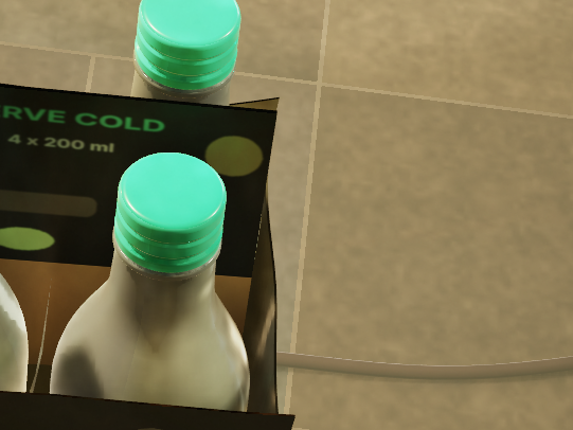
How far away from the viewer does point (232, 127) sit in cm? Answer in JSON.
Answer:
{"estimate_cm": 71.1}
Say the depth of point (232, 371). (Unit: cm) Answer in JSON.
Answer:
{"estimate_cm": 72.6}
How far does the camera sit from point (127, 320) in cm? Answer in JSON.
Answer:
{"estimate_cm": 70.8}
